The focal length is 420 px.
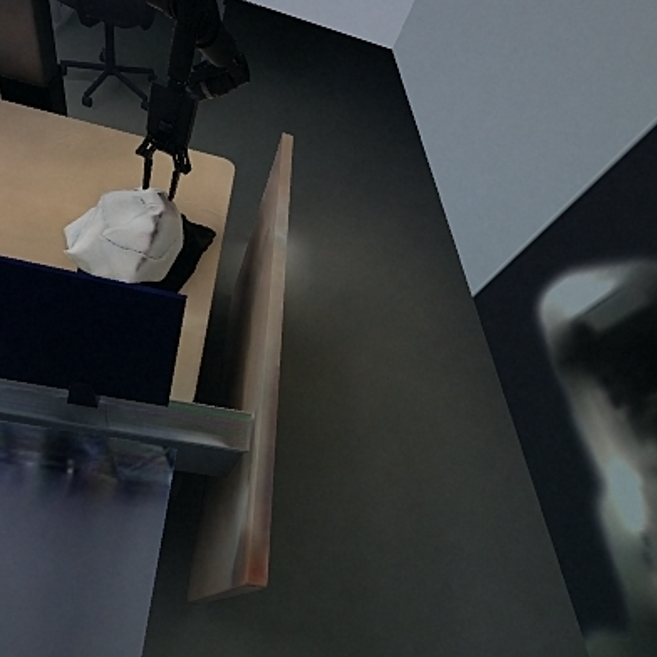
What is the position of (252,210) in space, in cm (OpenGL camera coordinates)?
(-45.8, 67.8, -244.6)

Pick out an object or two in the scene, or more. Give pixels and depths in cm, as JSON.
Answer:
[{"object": "crumpled white cloth", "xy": [139, 218], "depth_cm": 92.8}]

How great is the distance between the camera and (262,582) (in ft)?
2.036

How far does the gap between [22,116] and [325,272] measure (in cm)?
154.4

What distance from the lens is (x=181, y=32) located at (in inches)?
31.17

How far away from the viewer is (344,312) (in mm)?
2244

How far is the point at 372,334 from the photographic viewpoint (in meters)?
2.230

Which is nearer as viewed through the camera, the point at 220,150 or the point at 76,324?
the point at 76,324

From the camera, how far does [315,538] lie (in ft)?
4.925

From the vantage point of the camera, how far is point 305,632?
1309 millimetres

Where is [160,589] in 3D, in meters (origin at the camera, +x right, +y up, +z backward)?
(-0.534, -0.834, -1.197)

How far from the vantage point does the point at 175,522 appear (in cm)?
132.8

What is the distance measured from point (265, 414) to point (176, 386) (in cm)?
21.4

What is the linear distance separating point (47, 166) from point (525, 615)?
2.232m

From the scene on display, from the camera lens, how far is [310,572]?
56.12 inches

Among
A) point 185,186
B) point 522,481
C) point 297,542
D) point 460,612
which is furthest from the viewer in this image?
point 522,481

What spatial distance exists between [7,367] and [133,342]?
25.1 centimetres

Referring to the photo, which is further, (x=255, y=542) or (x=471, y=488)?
(x=471, y=488)
